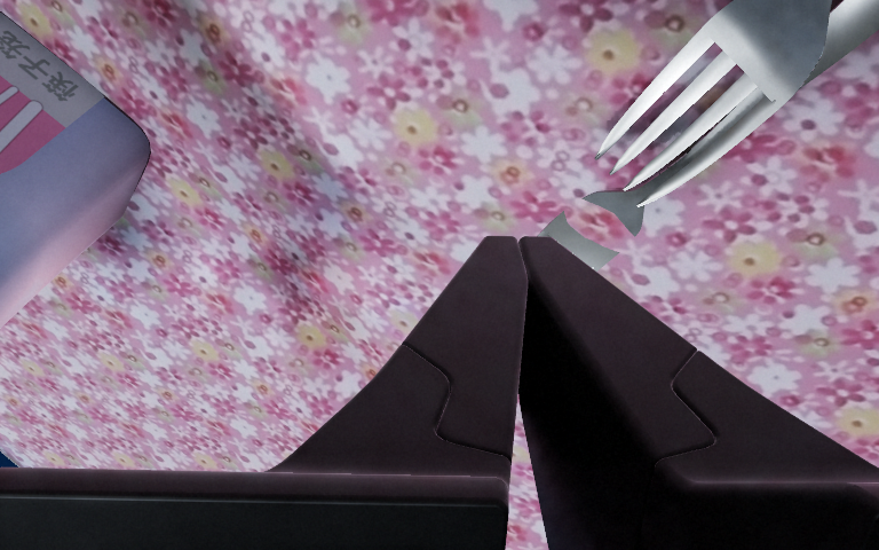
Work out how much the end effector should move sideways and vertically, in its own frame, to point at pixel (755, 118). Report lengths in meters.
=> 0.064m to the right, 0.015m down
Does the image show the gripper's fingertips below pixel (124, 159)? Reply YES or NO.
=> YES
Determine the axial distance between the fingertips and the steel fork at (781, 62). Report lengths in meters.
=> 0.094m
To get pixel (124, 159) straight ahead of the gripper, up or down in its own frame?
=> down
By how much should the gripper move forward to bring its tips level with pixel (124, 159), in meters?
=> 0.168m
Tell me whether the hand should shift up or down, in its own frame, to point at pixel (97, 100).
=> down
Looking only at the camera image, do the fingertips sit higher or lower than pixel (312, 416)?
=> higher
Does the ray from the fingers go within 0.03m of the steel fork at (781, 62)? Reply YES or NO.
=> NO
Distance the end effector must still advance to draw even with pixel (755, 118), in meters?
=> 0.094m
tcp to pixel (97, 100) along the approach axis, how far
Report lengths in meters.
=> 0.178m
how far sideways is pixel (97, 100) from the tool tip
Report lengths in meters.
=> 0.123m to the left
